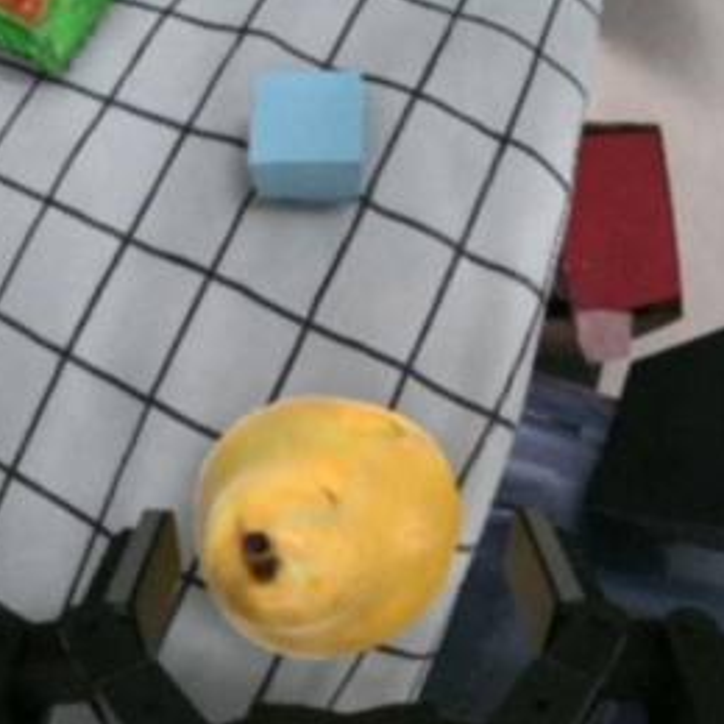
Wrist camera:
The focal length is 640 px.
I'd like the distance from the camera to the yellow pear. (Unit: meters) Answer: 0.131 meters.
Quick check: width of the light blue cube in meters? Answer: That'd be about 0.035 meters.
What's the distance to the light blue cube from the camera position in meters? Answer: About 0.199 meters.
